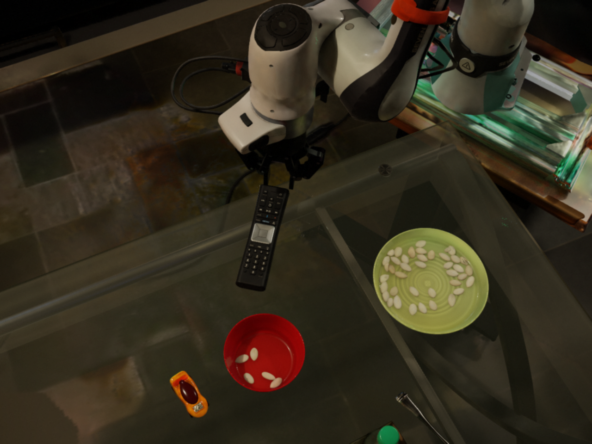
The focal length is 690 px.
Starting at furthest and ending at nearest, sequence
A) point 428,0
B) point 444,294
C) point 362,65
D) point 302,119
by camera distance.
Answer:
1. point 444,294
2. point 302,119
3. point 362,65
4. point 428,0

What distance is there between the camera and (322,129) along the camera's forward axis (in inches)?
86.39

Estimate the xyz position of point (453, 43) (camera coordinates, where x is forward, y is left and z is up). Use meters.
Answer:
(1.204, -0.274, 0.311)

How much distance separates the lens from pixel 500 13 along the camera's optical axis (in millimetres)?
1097

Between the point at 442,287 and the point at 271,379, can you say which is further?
the point at 442,287

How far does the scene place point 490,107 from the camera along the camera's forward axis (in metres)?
1.276

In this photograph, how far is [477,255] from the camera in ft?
3.710

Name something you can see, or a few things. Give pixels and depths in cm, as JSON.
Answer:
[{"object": "silver spoon", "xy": [406, 399], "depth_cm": 103.1}, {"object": "remote control", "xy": [265, 207], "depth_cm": 115.6}, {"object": "red bowl", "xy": [263, 329], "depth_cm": 106.9}, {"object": "green plate", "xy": [434, 269], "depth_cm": 113.7}]

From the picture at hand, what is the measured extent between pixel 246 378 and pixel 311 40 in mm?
505

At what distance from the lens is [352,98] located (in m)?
0.861

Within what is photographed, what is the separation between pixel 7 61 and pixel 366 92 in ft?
6.048

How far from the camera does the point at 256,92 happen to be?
906 mm

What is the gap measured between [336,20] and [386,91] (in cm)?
11.3

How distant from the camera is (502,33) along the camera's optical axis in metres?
1.123

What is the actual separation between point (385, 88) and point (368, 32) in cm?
8.2

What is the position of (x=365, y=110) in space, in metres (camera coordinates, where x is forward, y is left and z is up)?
(0.864, -0.086, 0.139)

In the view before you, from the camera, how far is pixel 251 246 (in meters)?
1.120
